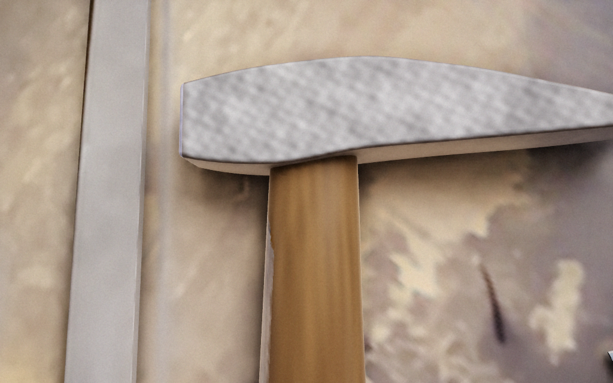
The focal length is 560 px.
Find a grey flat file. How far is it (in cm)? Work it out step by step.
Pixel: (96, 245)
Opposite edges: (76, 190), (144, 193)
Size in pixels = √((144 - 76)² + (193 - 190)²) = 68 px
Actual size ≈ 2.1 cm
Distance from the camera = focal length × actual size / size in pixels = 560 × 2.1 / 68 = 17.3 cm
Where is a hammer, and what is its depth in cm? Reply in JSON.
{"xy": [336, 110], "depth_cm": 15.1}
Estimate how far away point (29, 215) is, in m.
0.181
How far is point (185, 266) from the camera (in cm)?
17.6
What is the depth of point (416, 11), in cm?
18.2
